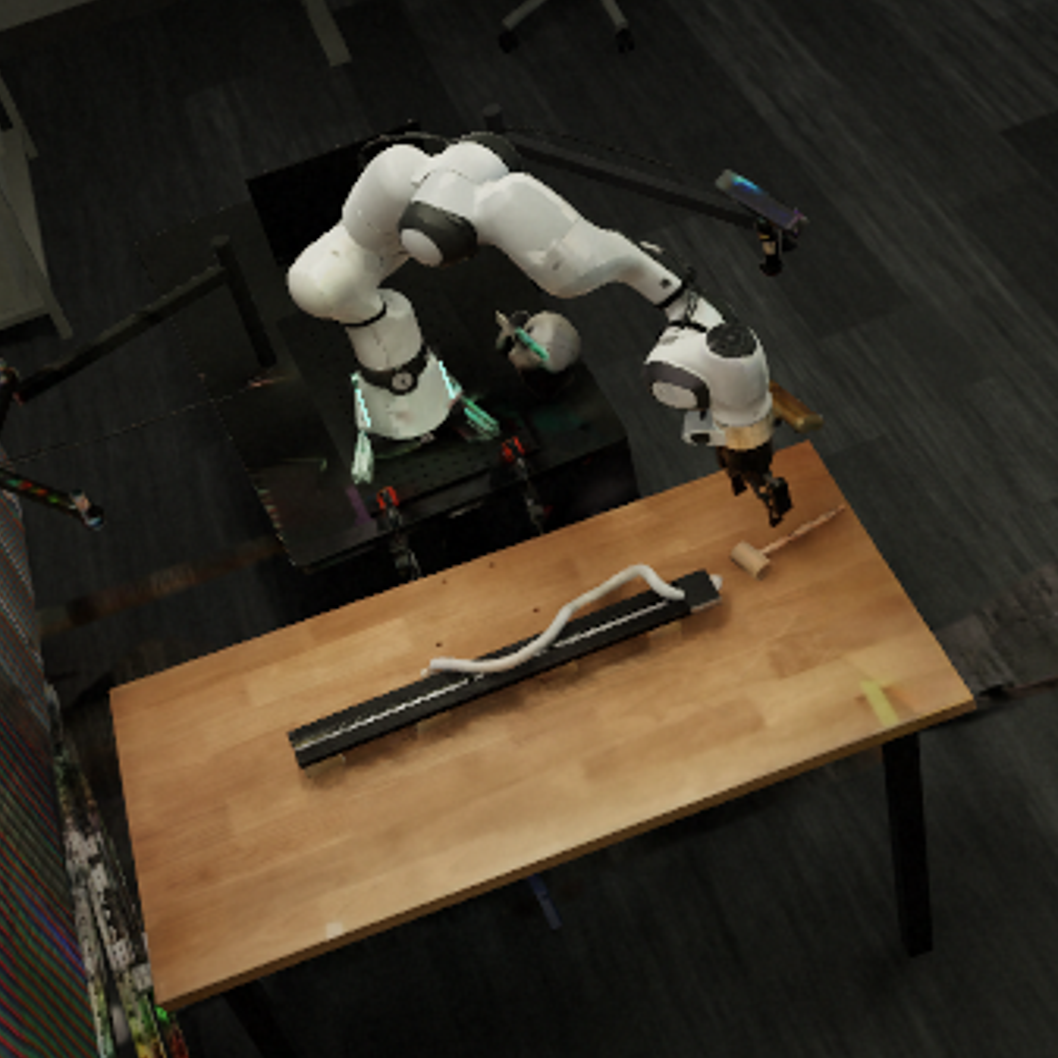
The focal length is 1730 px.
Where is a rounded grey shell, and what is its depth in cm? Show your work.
Position in the image: (541, 368)
Endpoints: (538, 313), (538, 398)
Apparent size = 398 - 313 = 85 px
Real size ≈ 14.6 cm
Distance from the camera = focal length * real size / apparent size = 1730 * 14.6 / 85 = 297.2 cm
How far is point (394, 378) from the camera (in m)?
2.816
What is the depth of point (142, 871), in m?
2.493
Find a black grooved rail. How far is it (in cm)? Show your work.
Position in the image: (406, 711)
Endpoints: (295, 756), (721, 585)
Apparent size = sqrt((721 - 295)^2 + (756 - 585)^2) = 459 px
Real size ≈ 67.7 cm
Distance from the camera = focal length * real size / apparent size = 1730 * 67.7 / 459 = 255.2 cm
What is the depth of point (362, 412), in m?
2.950
